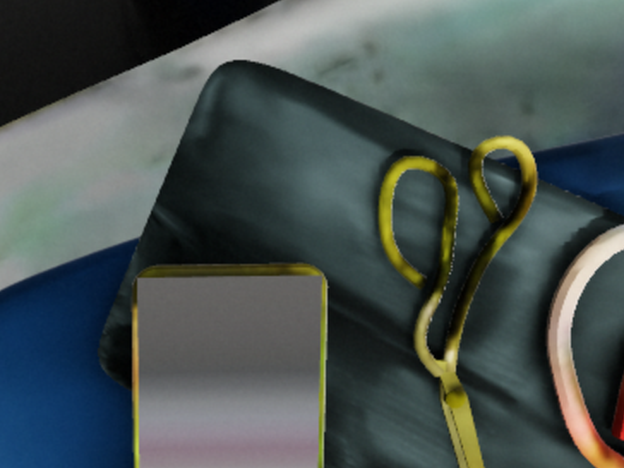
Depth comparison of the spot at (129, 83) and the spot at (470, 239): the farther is the spot at (129, 83).
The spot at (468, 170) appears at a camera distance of 23.2 centimetres.
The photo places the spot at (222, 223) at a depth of 22.1 centimetres.
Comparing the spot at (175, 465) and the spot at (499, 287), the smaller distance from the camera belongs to the spot at (175, 465).
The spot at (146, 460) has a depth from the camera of 17.2 centimetres.
